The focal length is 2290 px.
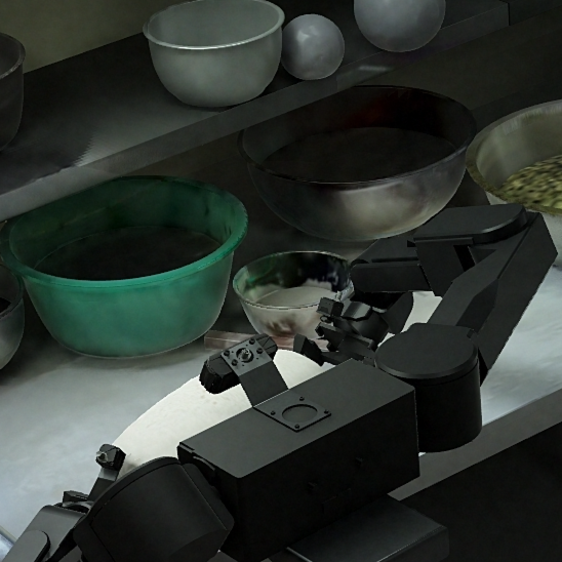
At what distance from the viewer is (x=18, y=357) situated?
11.129 feet

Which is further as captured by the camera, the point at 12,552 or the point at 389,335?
the point at 389,335

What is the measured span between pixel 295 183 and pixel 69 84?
1.259ft

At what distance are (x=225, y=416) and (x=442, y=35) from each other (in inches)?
34.91

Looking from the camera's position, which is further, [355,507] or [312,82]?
[312,82]

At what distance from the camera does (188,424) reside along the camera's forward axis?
2.95m

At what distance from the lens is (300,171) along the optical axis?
3.72m

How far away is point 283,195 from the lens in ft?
11.80

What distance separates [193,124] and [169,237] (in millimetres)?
269

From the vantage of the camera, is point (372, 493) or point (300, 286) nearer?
point (372, 493)

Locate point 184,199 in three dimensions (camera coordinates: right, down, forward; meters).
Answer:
(-0.150, -0.126, 3.543)

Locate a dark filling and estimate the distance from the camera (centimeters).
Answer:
[96,251], 350.1 centimeters

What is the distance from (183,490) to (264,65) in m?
1.03

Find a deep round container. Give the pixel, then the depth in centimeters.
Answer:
[233,44], 327.6 centimeters

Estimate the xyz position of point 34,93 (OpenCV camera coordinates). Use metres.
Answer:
(-0.374, -0.284, 3.465)

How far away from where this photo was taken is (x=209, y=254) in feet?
10.84

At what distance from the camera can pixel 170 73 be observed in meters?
3.33

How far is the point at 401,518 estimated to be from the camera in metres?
2.57

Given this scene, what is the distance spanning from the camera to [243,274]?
342.0 cm
